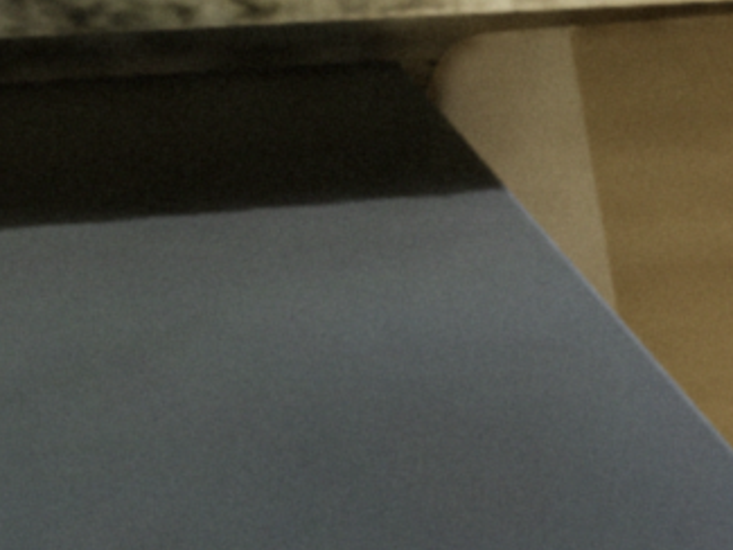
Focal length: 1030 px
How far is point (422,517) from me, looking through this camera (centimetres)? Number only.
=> 7.6
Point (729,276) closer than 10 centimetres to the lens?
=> no
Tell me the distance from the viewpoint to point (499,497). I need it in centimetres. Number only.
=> 7.8
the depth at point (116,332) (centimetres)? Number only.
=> 10.7
